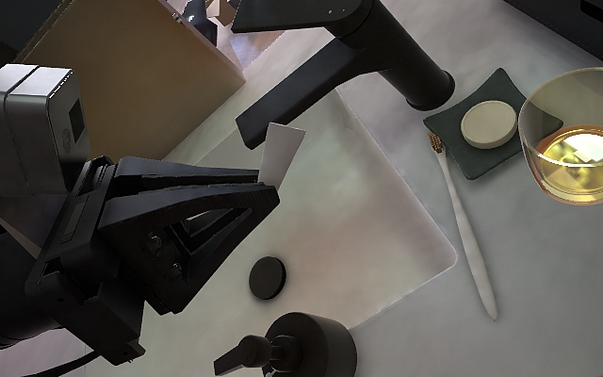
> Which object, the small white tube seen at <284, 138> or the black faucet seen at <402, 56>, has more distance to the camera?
the black faucet
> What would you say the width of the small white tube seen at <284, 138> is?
around 1.6 centimeters
